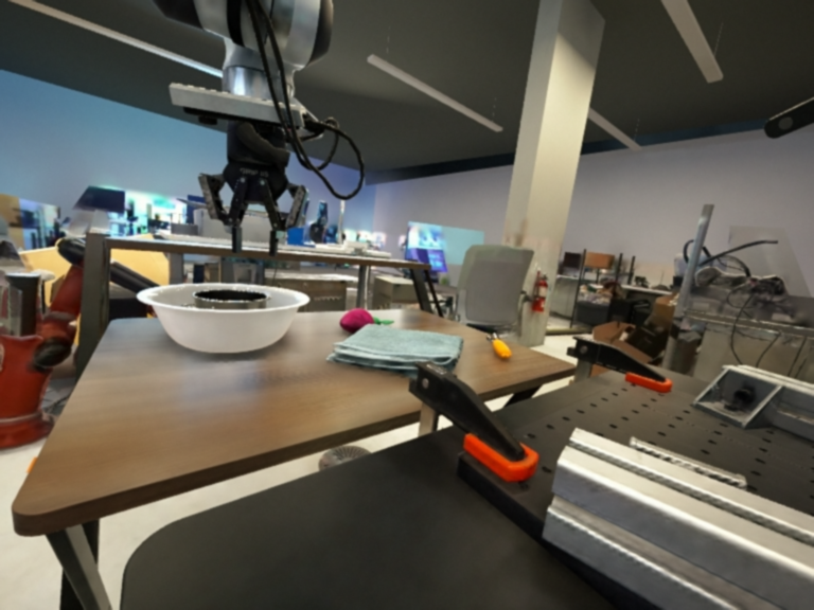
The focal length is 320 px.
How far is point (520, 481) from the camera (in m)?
0.179
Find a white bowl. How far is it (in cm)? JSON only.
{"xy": [184, 326], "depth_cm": 38.2}
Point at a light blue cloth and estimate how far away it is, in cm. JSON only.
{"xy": [370, 346], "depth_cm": 45.2}
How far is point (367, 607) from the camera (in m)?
0.120
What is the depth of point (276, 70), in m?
0.402
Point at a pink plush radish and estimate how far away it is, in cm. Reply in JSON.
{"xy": [359, 319], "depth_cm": 57.3}
